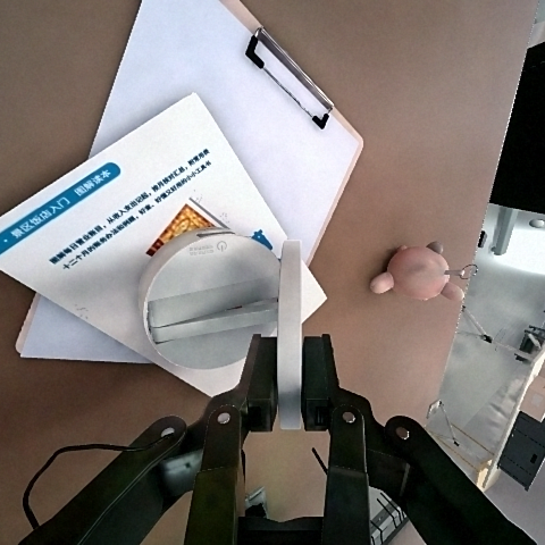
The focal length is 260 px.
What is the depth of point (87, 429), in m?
0.233
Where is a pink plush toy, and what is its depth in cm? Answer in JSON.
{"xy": [425, 271], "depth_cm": 35.3}
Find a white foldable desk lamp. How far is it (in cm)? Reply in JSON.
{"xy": [198, 284], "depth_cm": 19.2}
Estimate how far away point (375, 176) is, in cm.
34.3
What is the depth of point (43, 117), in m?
0.162
